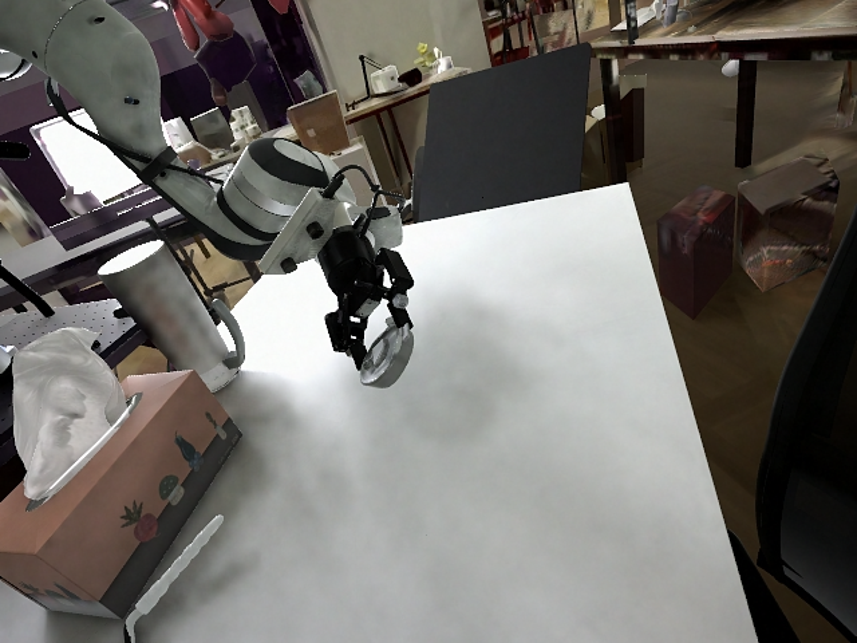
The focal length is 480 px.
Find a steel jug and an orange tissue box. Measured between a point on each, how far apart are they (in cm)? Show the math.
Steel jug: at (157, 281), depth: about 66.7 cm
Orange tissue box: at (79, 557), depth: about 44.7 cm
Offset in the image plane: about 27.8 cm
Depth offset = 66.7 - 44.7 = 22.0 cm
Total distance = sqrt(offset in the image plane^2 + depth offset^2) = sqrt(27.8^2 + 22.0^2) = 35.5 cm
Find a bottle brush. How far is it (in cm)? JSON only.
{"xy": [198, 541], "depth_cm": 47.3}
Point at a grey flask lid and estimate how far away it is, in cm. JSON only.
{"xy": [398, 347], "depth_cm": 52.5}
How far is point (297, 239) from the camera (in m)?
0.59
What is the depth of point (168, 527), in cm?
53.6
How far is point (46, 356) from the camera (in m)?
0.56
